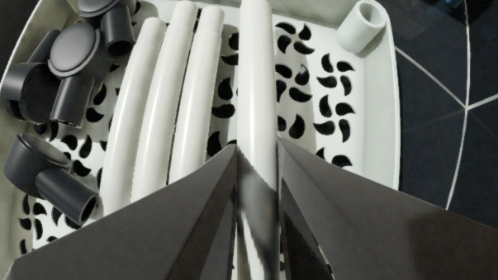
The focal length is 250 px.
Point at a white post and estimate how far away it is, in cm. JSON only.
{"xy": [255, 7], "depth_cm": 9.6}
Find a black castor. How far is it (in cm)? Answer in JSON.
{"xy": [80, 39], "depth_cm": 9.7}
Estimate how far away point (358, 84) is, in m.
0.132
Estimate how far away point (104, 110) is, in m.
0.112
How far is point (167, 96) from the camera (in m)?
0.103
